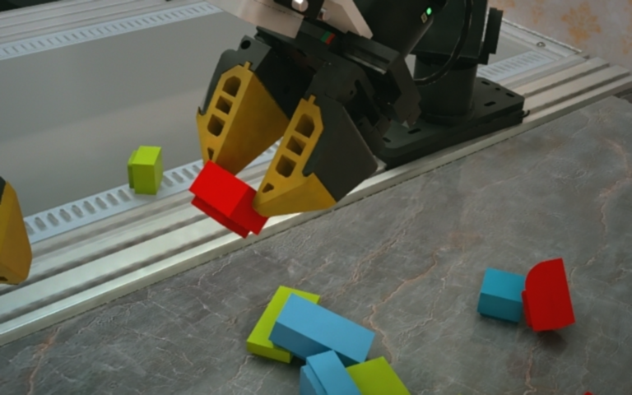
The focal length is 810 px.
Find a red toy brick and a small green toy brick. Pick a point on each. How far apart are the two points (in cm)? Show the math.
Red toy brick: at (550, 291), depth ≈ 56.4 cm
Small green toy brick: at (144, 177), depth ≈ 70.6 cm
Offset across the image ≈ 32.5 cm
Depth offset = 70.6 − 56.4 = 14.2 cm
Total distance = √(offset across the image² + depth offset²) = √(32.5² + 14.2²) = 35.5 cm
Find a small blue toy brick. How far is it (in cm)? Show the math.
Pixel: (508, 291)
Opposite edges: (496, 319), (508, 272)
Size in the image = √((508 − 496)² + (319 − 272)²) = 49 px
Physical size ≈ 3.7 cm
Depth = focal length × physical size ÷ size in the image = 810 × 3.7 ÷ 49 = 61.2 cm
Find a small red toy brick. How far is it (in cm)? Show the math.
Pixel: (232, 213)
Opposite edges: (195, 178), (264, 224)
Size in the image = √((264 − 195)² + (224 − 178)²) = 83 px
Physical size ≈ 4.4 cm
Depth = focal length × physical size ÷ size in the image = 810 × 4.4 ÷ 83 = 42.9 cm
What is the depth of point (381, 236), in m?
0.682
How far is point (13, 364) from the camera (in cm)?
54.1
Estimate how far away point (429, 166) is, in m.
0.797
